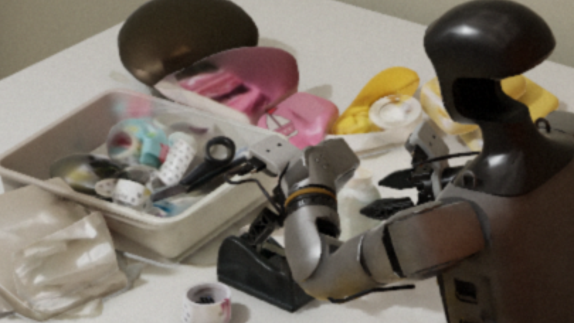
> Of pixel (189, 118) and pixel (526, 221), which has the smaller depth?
Pixel (189, 118) and pixel (526, 221) differ in depth, and the closer of them is pixel (526, 221).
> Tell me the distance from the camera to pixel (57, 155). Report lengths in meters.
From the viewpoint of this photo, pixel (57, 155) is 3.06 metres away.
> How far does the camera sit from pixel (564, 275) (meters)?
Relative to the camera, pixel (564, 275) sits at a depth of 2.39 metres.
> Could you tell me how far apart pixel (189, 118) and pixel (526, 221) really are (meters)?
The straight-line distance between pixel (189, 118) and pixel (526, 221) is 0.88 metres.
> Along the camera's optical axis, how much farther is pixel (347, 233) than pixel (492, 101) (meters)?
The range offset of pixel (347, 233) beyond pixel (492, 101) is 0.47 metres.
